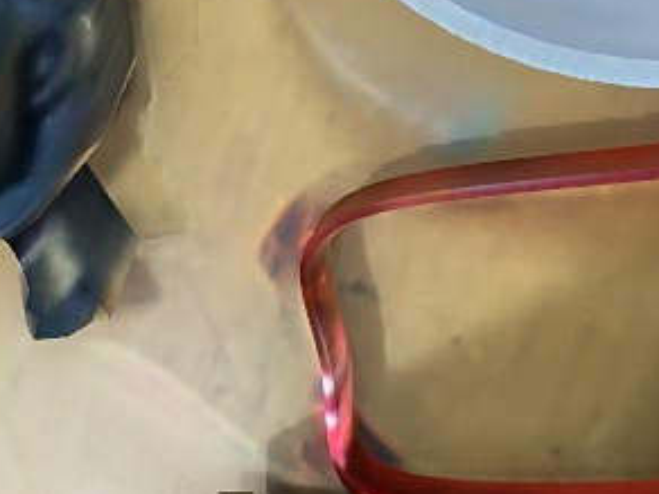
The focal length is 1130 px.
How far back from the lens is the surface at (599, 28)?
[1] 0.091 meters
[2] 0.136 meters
[1]
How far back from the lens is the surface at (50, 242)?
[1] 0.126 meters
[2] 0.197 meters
[1]
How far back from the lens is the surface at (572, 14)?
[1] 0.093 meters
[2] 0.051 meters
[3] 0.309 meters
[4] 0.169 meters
[1]
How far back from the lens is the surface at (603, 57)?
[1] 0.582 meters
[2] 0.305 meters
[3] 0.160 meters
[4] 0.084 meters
[4]
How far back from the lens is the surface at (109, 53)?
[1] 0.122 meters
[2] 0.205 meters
[1]
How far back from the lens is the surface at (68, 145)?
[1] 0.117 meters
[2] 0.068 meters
[1]
